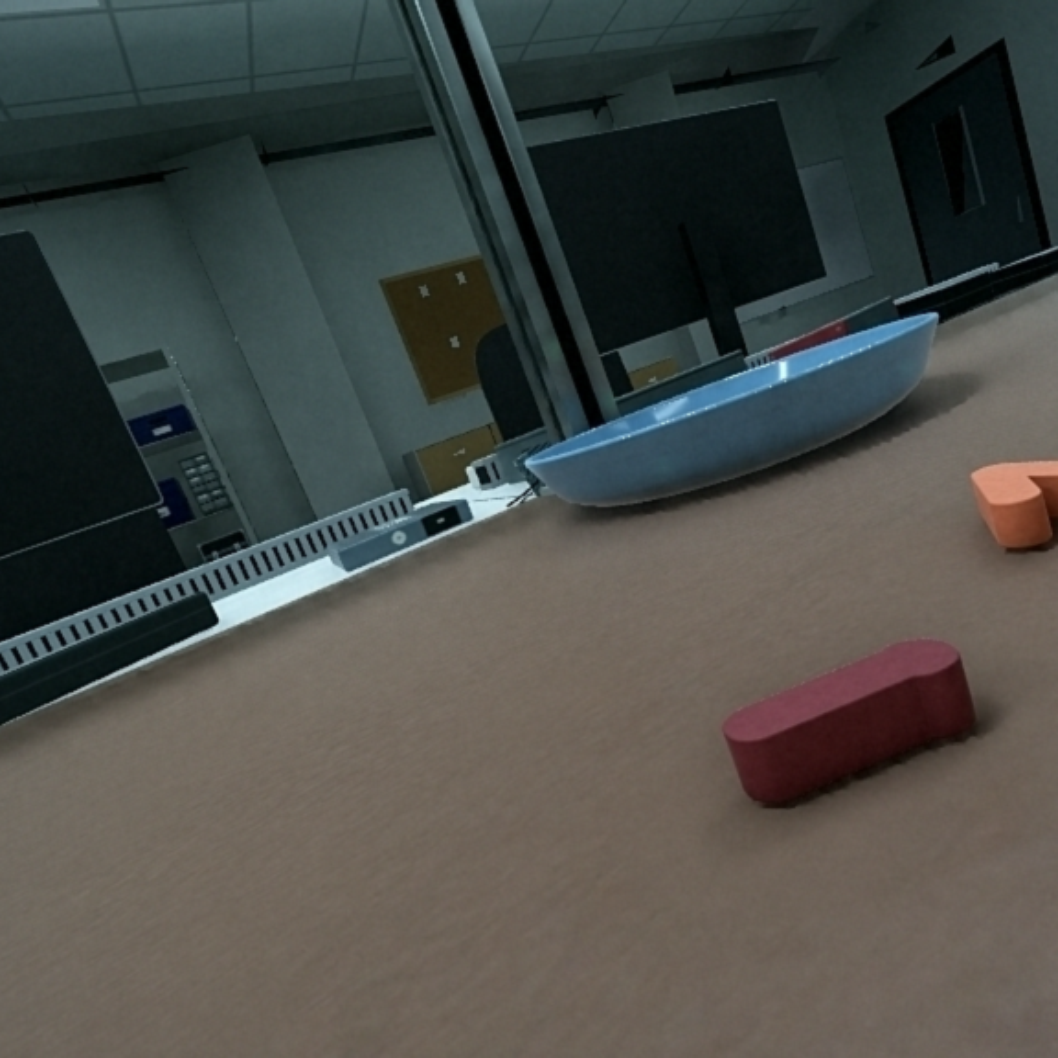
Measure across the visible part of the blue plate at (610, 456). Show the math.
Real size ≈ 15.8 cm
Edge pixels: (554, 492), (929, 356)
Size in the image = √((929 − 554)² + (492 − 356)²) = 399 px
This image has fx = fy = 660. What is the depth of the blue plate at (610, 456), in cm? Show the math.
Distance from the camera = focal length × real size / size in the image = 660 × 15.8 / 399 = 26.1 cm
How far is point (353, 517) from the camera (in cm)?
77.0
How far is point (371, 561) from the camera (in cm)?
53.3
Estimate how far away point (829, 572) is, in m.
0.134
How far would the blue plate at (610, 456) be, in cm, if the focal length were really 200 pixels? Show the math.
Distance from the camera = focal length × real size / size in the image = 200 × 15.8 / 399 = 7.9 cm
